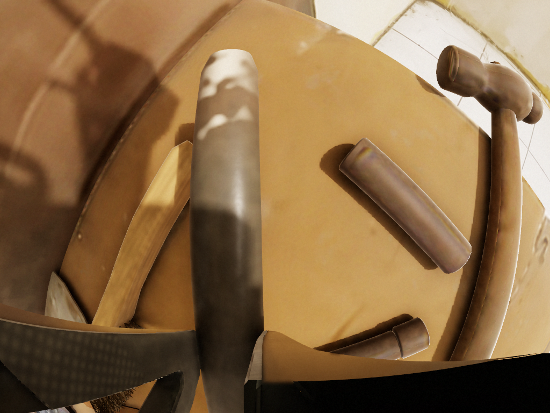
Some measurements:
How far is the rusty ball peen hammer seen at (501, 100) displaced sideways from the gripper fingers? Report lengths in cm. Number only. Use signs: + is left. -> -13.9
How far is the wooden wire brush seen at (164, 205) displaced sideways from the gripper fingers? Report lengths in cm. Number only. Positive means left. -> 3.7
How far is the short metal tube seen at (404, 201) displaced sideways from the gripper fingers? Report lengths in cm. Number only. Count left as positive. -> -6.6
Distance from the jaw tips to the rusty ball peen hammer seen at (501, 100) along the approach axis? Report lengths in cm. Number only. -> 1.9
